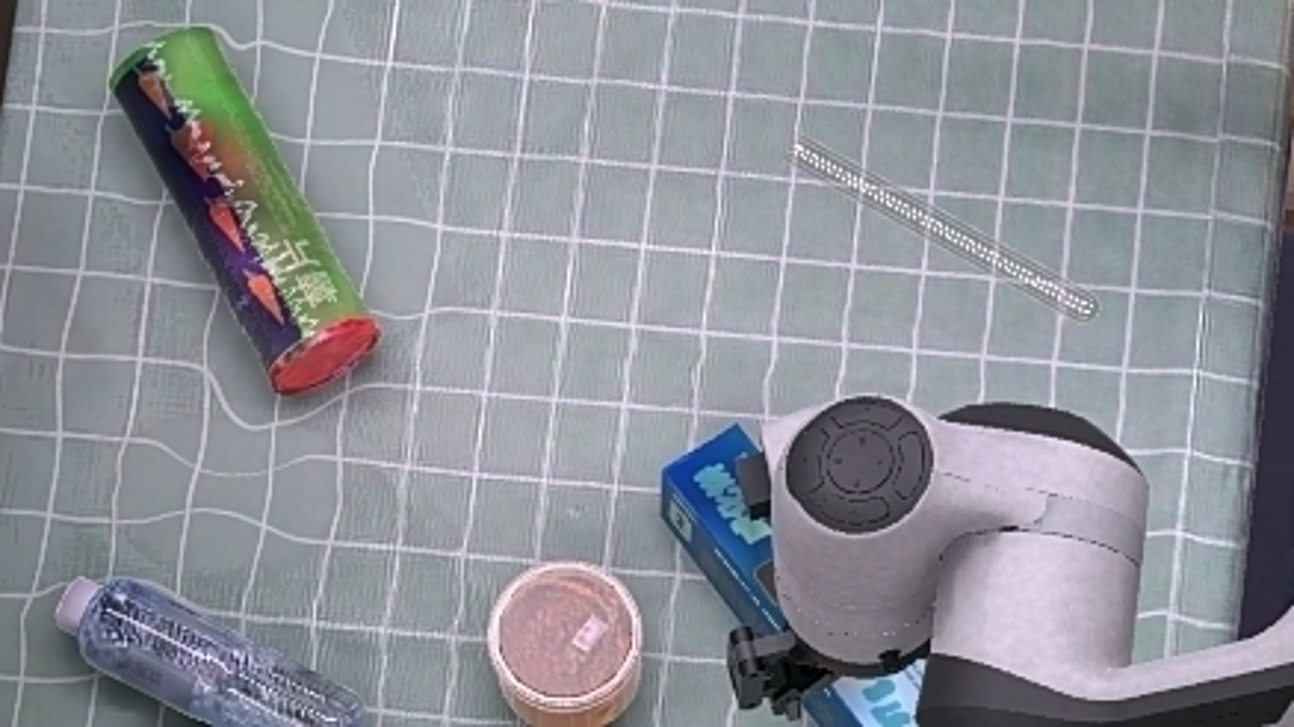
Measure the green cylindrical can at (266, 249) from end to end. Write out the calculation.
True span ~ 21.2 cm
Opposite edges: (153, 41), (336, 377)
Span in pixels = sqrt((336 - 153)**2 + (377 - 41)**2) = 383 px
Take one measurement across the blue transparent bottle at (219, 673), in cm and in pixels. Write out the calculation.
True span ~ 5.0 cm
Opposite edges: (197, 719), (239, 635)
Span in pixels = sqrt((239 - 197)**2 + (719 - 635)**2) = 94 px
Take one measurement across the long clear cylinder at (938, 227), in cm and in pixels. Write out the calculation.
True span ~ 19.8 cm
Opposite edges: (788, 145), (1098, 315)
Span in pixels = sqrt((1098 - 788)**2 + (315 - 145)**2) = 354 px
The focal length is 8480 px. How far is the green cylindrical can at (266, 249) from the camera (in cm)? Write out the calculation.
Distance from the camera = focal length * true span / span in pixels = 8480 * 21.2 / 383 = 469.4 cm
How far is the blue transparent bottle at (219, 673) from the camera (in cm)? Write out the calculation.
Distance from the camera = focal length * true span / span in pixels = 8480 * 5.0 / 94 = 451.1 cm
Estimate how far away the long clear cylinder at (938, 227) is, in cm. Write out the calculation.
Distance from the camera = focal length * true span / span in pixels = 8480 * 19.8 / 354 = 474.3 cm
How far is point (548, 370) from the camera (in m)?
4.671
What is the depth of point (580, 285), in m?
4.689
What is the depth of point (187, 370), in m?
4.672
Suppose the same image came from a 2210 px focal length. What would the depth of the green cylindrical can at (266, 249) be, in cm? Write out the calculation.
Distance from the camera = focal length * true span / span in pixels = 2210 * 21.2 / 383 = 122.3 cm
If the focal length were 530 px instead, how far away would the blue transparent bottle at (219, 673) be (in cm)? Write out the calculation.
Distance from the camera = focal length * true span / span in pixels = 530 * 5.0 / 94 = 28.2 cm
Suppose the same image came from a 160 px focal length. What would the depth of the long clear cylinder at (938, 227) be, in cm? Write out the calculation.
Distance from the camera = focal length * true span / span in pixels = 160 * 19.8 / 354 = 8.9 cm
